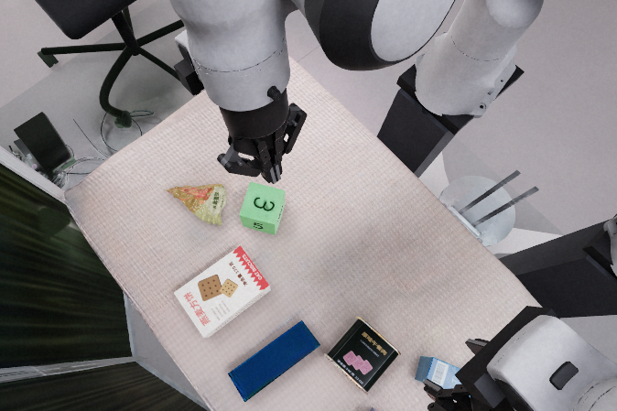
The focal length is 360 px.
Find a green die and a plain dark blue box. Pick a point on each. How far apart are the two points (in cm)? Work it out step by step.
Green die: at (261, 218), depth ≈ 65.3 cm
Plain dark blue box: at (289, 355), depth ≈ 62.6 cm
Gap across the image ≈ 24.8 cm
Depth gap = 65.3 - 62.6 = 2.7 cm
Distance = sqrt(gap across the image^2 + depth gap^2) = sqrt(24.8^2 + 2.7^2) = 24.9 cm
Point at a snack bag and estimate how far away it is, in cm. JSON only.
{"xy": [193, 198], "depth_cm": 69.9}
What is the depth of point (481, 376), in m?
0.279
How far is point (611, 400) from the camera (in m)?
0.231
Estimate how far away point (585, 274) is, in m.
0.717
